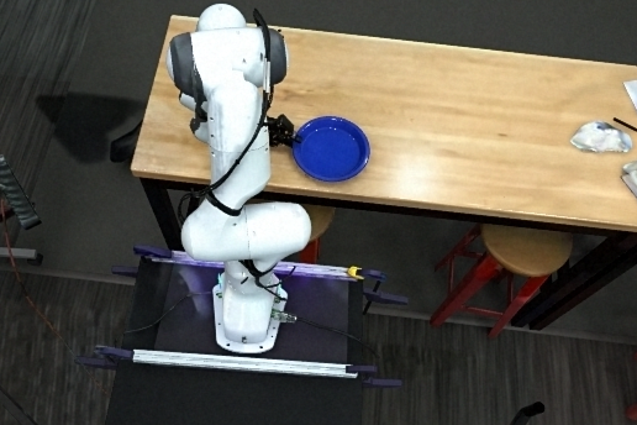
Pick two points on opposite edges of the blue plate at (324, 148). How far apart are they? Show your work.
Physical size ≈ 22.2 cm
Edges: (292, 148), (370, 148)
Apparent size = 370 - 292 = 78 px
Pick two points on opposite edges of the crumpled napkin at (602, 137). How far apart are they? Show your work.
Physical size ≈ 17.7 cm
Edges: (571, 137), (630, 137)
Apparent size = 630 - 571 = 59 px
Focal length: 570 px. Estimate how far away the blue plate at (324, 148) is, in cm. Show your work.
Distance = focal length · physical size / apparent size = 570 · 22.2 / 78 = 162.2 cm
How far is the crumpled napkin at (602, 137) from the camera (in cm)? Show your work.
Distance = focal length · physical size / apparent size = 570 · 17.7 / 59 = 171.0 cm
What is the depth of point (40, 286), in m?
2.48
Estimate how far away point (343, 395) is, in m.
1.38
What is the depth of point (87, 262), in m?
2.54
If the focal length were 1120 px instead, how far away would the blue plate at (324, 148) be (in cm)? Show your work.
Distance = focal length · physical size / apparent size = 1120 · 22.2 / 78 = 318.8 cm
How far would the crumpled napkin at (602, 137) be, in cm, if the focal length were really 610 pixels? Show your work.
Distance = focal length · physical size / apparent size = 610 · 17.7 / 59 = 183.0 cm
